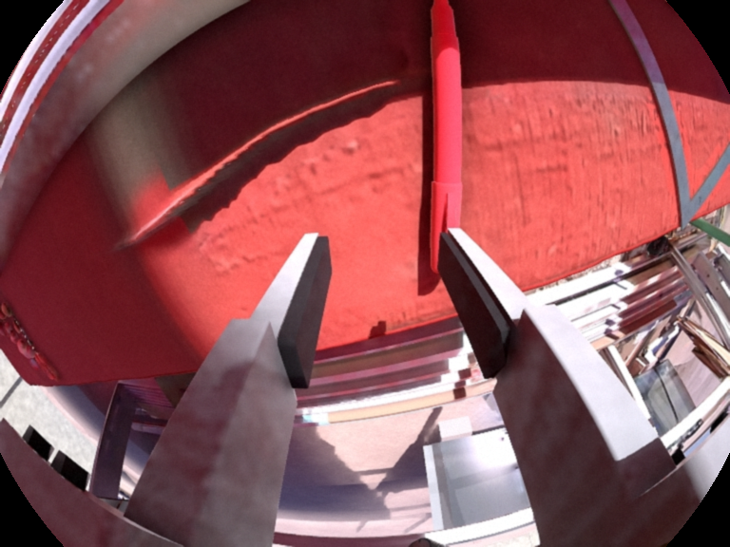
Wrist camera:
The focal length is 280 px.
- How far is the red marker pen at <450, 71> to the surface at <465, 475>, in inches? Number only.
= 63.2
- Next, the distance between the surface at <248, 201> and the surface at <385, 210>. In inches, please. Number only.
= 2.5
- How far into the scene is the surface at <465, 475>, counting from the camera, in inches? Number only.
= 44.3
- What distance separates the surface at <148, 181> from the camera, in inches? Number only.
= 4.4
